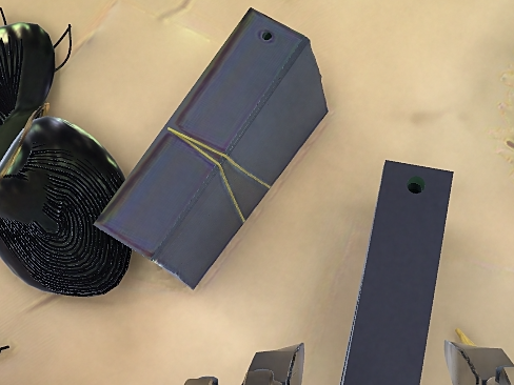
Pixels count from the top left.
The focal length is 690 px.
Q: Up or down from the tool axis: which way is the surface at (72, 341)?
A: Down.
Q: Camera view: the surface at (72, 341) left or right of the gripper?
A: Left.
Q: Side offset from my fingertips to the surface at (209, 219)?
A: Left by 76 millimetres.
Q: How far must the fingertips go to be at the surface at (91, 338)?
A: 198 millimetres.
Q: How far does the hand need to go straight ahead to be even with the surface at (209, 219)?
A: 107 millimetres.
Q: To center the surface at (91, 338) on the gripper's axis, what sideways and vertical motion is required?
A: Left by 145 millimetres; down by 34 millimetres.
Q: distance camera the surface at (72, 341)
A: 367 millimetres.
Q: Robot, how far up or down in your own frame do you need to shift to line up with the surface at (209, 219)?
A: Up by 32 millimetres.
